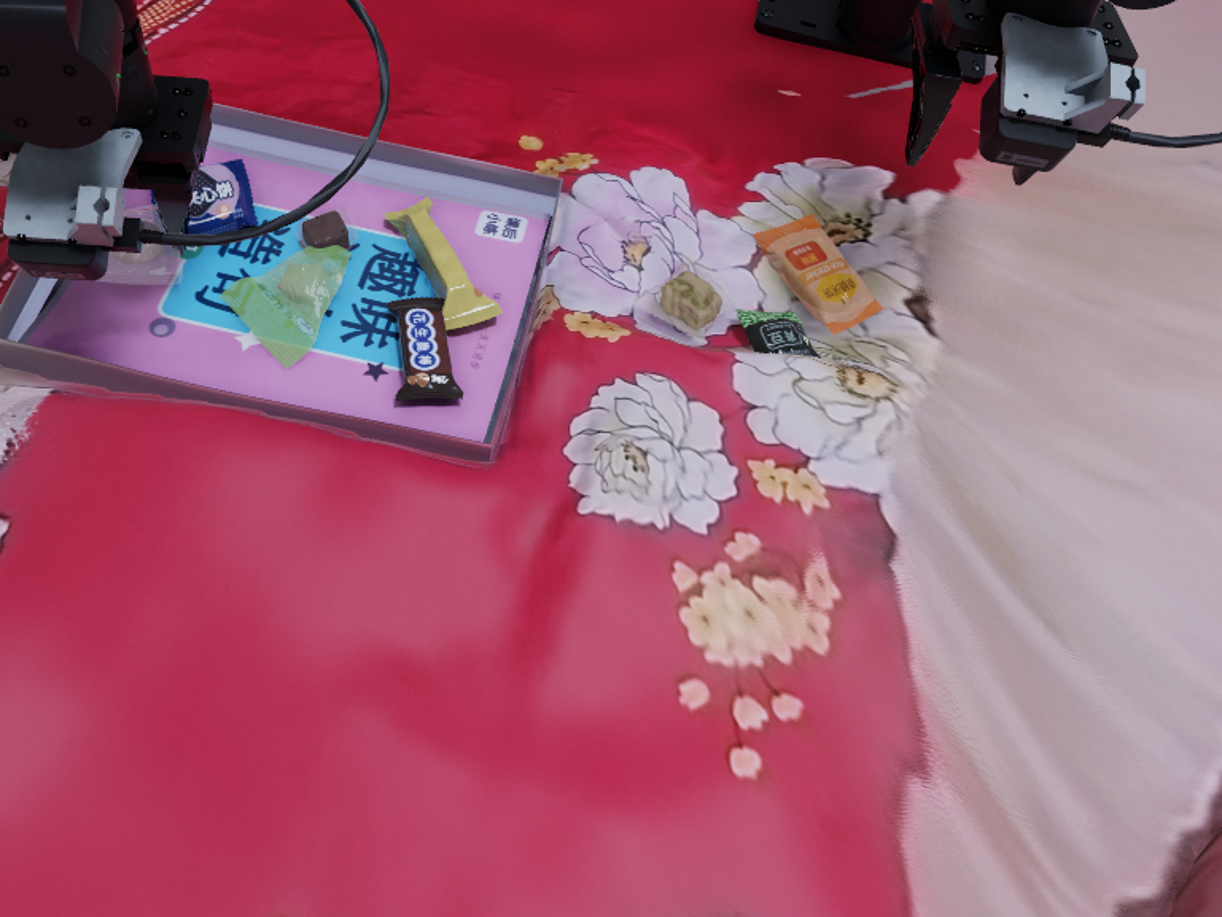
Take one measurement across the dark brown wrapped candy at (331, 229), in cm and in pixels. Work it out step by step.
Real size ≈ 4.0 cm
Edges: (297, 229), (358, 229)
Apparent size = 358 - 297 = 61 px
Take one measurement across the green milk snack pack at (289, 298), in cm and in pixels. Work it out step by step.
Real size ≈ 8.1 cm
Edges: (253, 332), (345, 249)
Apparent size = √((345 - 253)² + (332 - 249)²) = 124 px
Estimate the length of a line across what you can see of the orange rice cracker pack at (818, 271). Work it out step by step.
Real size ≈ 4.5 cm
Edges: (793, 291), (841, 254)
Apparent size = √((841 - 793)² + (291 - 254)²) = 61 px
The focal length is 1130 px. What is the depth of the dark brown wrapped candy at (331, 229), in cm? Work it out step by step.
Distance = focal length × real size / apparent size = 1130 × 4.0 / 61 = 74.1 cm
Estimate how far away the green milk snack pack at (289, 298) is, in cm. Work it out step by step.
Distance = focal length × real size / apparent size = 1130 × 8.1 / 124 = 73.8 cm
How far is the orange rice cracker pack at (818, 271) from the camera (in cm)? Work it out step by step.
Distance = focal length × real size / apparent size = 1130 × 4.5 / 61 = 83.4 cm
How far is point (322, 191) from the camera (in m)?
0.59
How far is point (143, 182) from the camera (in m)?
0.61
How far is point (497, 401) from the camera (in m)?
0.74
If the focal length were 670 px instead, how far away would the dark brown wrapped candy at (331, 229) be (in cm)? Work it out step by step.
Distance = focal length × real size / apparent size = 670 × 4.0 / 61 = 43.9 cm
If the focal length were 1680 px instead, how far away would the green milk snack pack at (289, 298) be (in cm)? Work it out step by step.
Distance = focal length × real size / apparent size = 1680 × 8.1 / 124 = 109.7 cm
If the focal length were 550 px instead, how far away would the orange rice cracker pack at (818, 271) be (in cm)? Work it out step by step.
Distance = focal length × real size / apparent size = 550 × 4.5 / 61 = 40.6 cm
